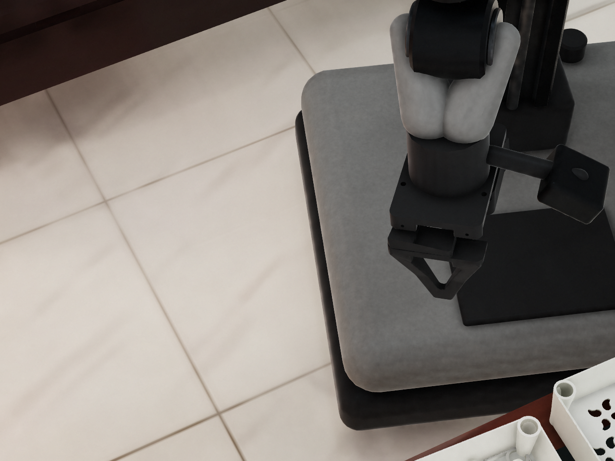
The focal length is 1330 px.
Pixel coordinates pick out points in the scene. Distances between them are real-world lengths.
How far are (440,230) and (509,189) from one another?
71.4cm

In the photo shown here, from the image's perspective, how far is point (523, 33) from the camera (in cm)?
148.6

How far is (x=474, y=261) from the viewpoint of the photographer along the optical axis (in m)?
0.916

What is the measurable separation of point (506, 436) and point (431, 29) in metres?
0.374

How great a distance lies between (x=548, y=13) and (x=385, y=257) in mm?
337

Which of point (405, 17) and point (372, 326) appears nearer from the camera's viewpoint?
point (405, 17)

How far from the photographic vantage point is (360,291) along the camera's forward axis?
5.058 ft

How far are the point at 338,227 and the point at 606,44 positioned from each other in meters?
0.467

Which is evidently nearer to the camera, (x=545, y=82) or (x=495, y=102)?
(x=495, y=102)

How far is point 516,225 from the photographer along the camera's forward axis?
62.37 inches

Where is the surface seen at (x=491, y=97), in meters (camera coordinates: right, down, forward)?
(0.121, -0.088, 0.875)

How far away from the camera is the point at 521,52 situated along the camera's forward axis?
1510 mm

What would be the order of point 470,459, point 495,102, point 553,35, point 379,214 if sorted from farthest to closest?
1. point 379,214
2. point 553,35
3. point 470,459
4. point 495,102

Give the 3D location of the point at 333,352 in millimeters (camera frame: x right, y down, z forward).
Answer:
(31, 147, 1610)

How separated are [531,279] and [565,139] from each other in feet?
0.694

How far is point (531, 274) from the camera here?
5.061ft

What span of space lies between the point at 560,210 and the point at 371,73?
86.2cm

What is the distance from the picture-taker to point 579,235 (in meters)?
1.575

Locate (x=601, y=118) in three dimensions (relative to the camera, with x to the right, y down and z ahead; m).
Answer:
(0.374, -0.142, 1.691)

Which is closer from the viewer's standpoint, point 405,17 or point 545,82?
point 405,17

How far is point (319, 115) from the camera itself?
5.613 ft

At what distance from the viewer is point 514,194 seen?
5.320 feet

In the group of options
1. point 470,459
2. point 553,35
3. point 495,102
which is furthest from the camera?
point 553,35
